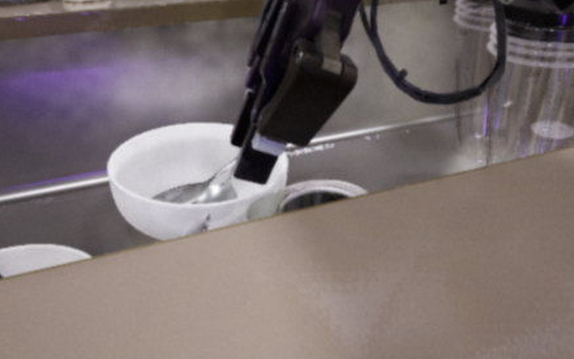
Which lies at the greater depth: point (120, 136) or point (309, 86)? point (120, 136)
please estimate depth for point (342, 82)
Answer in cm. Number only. 22.7
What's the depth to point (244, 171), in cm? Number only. 30.2
